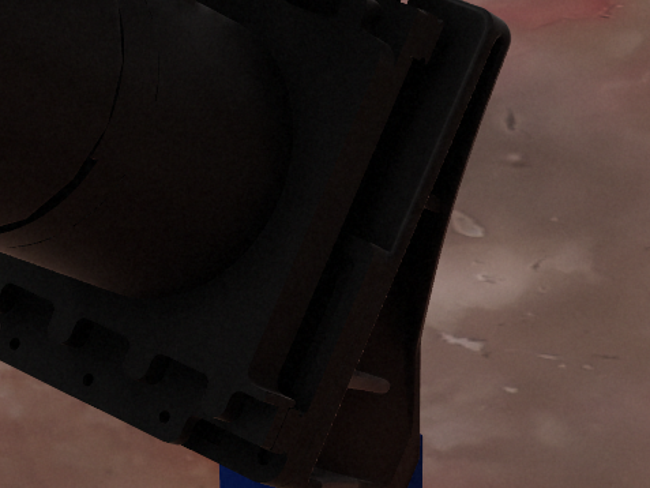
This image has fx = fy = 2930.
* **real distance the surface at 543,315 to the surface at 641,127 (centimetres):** 12.6
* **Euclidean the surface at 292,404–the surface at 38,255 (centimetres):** 5.7
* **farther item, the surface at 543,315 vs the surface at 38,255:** surface at 543,315
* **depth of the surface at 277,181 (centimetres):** 54.5
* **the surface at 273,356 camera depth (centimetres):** 54.7
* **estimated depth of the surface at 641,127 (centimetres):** 101.0
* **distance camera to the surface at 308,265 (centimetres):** 54.7
